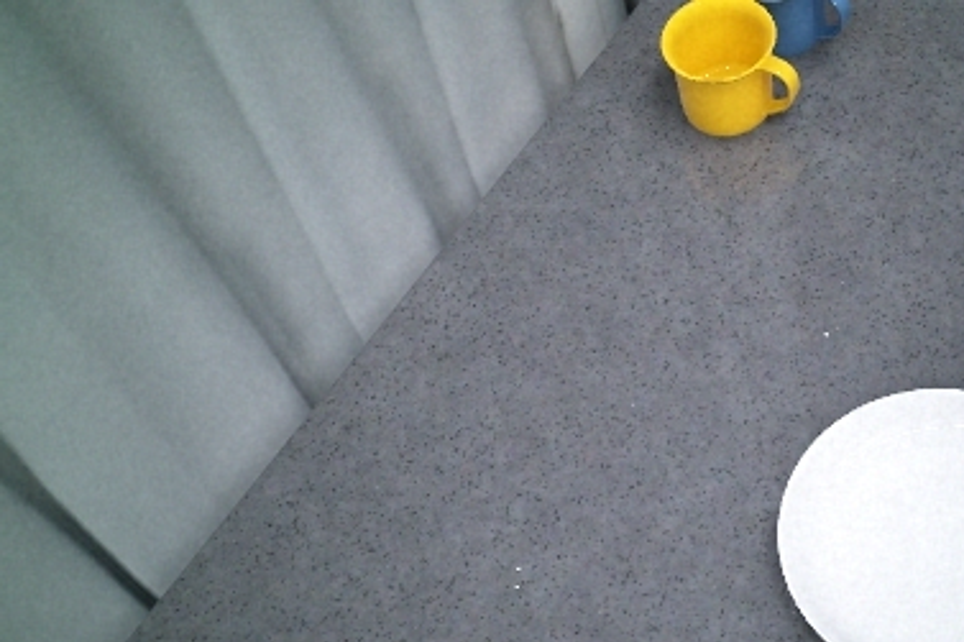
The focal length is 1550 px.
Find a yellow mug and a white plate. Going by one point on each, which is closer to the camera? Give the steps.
Yellow mug: pixel (740, 52), depth ~ 108.1 cm
White plate: pixel (903, 487), depth ~ 91.2 cm
Compare the depths: 91.2 < 108.1
Closer: white plate
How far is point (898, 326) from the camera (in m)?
0.974
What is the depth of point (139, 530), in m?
0.948
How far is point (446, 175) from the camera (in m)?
1.069
